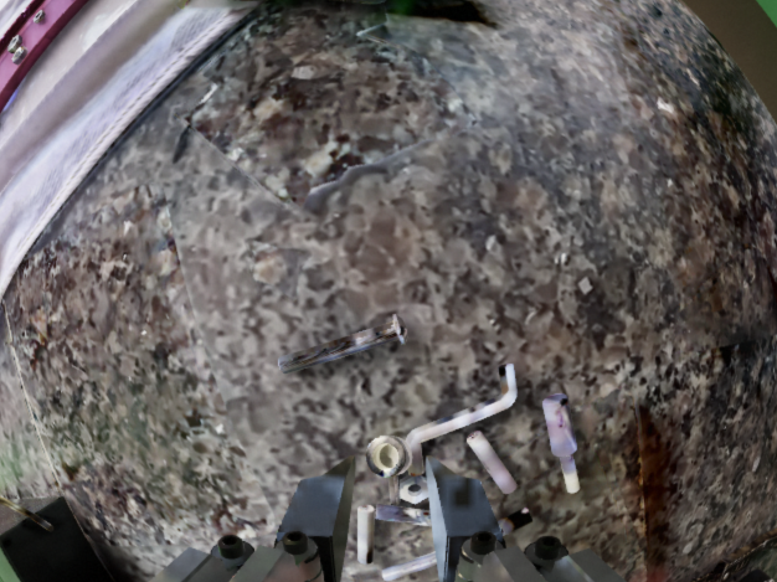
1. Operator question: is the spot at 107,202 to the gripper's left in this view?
yes
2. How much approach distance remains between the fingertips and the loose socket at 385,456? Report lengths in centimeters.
About 0.9 cm along the axis.
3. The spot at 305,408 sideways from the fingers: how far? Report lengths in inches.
Roughly 1.3 in left.
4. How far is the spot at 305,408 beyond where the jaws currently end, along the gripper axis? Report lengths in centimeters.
Close to 1.4 cm.
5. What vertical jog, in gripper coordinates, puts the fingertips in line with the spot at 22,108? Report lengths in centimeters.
Shift 18.9 cm up.
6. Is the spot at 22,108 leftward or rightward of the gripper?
Going by the photo, left.
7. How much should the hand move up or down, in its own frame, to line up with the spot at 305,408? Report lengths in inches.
It's 0.7 in up.
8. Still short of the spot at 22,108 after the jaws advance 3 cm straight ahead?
no
